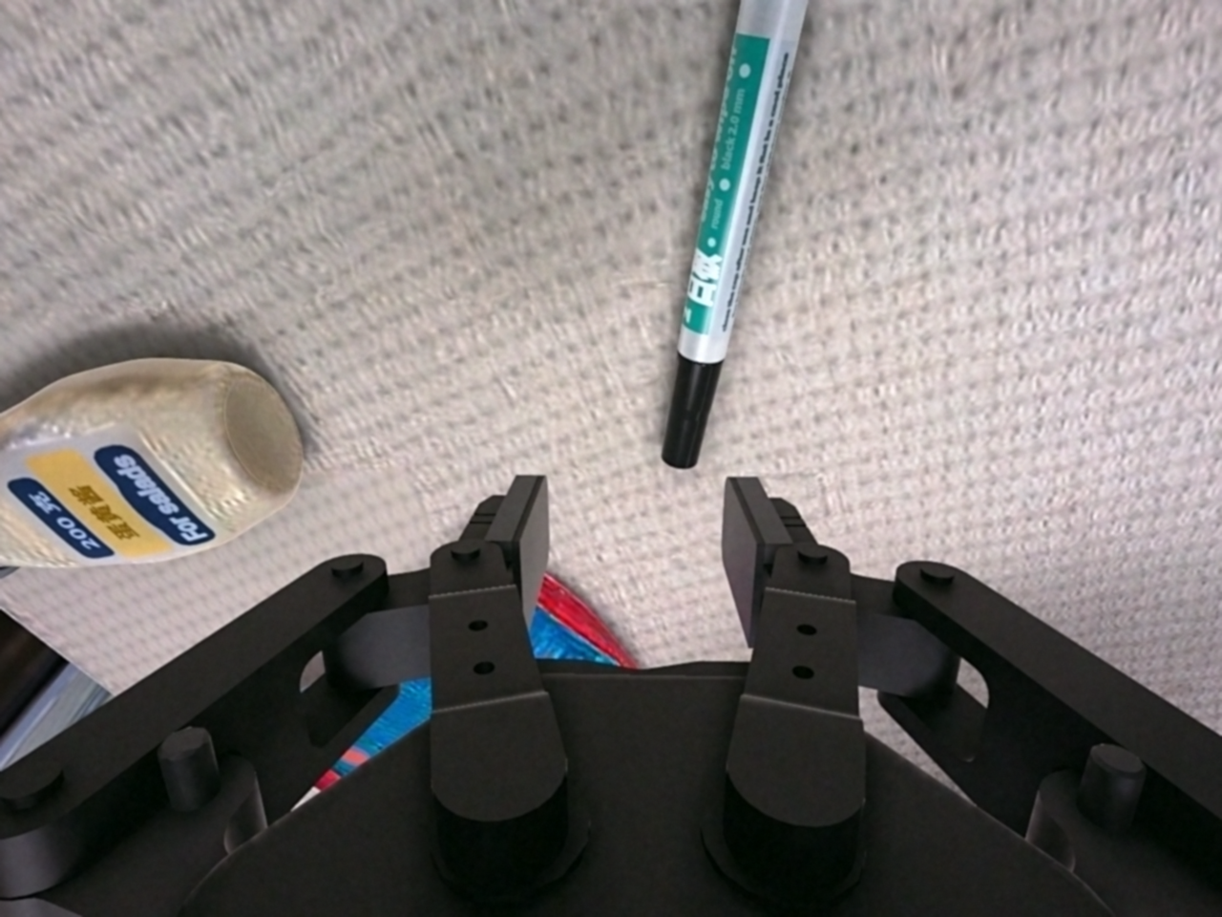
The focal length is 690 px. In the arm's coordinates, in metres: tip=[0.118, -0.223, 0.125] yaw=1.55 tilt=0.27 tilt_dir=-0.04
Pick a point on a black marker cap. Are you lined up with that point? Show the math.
Black marker cap: at (682, 418)
Spot straight below the gripper: (635, 339)
Offset right in the image ≈ 0.016 m
Offset up in the image ≈ -0.024 m
Image right, in the arm's axes = (cos(yaw), sin(yaw)) = (cos(1.55), sin(1.55)) = (0.021, 1.000)
Image up, in the arm's axes = (-sin(yaw), cos(yaw)) = (-1.000, 0.021)
Move = offset right · image right + offset up · image up = 0.016 · (0.021, 1.000) + (-0.024) · (-1.000, 0.021) = (0.024, 0.015) m
Goal = tip + move = (0.118, -0.223) + (0.024, 0.015) = (0.142, -0.208) m
Distance to move = √(0.024² + 0.015²) = 0.028 m
Lined up (within 0.02 m)? 0.028 ≥ 0.02, so no
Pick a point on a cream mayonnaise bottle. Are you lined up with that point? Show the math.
Cream mayonnaise bottle: at (168, 449)
Spot straight below the gripper: (635, 339)
Offset right in the image ≈ -0.148 m
Offset up in the image ≈ -0.019 m
Image right, in the arm's axes = (cos(yaw), sin(yaw)) = (cos(1.55), sin(1.55)) = (0.021, 1.000)
Image up, in the arm's axes = (-sin(yaw), cos(yaw)) = (-1.000, 0.021)
Move = offset right · image right + offset up · image up = -0.148 · (0.021, 1.000) + (-0.019) · (-1.000, 0.021) = (0.016, -0.148) m
Goal = tip + move = (0.118, -0.223) + (0.016, -0.148) = (0.134, -0.371) m
Distance to move = √(0.016² + (-0.148)²) = 0.149 m
Lined up (within 0.02 m)? 0.149 ≥ 0.02, so no
